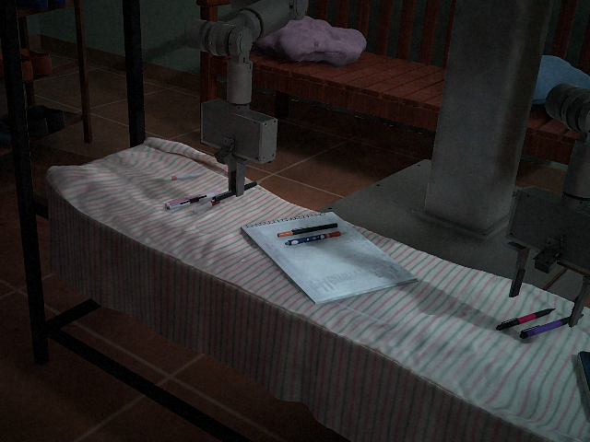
The spiral notebook seen at (347, 275) sits 4.1 feet from the camera.
The scene depth at the spot at (116, 143) is 10.2 feet.
Looking at the navy pen seen at (292, 241) and the spot at (13, 238), the camera sits closer to the navy pen seen at (292, 241).
In this image, the depth of the purple pen seen at (552, 325) is roughly 3.7 feet.
The distance of the spot at (433, 173) from the spot at (13, 238) is about 4.7 feet.
The navy pen seen at (292, 241) lies at a distance from the purple pen seen at (552, 325) of about 1.6 feet.
From the viewpoint of this photo, the spot at (433, 173) is 5.1 feet away.
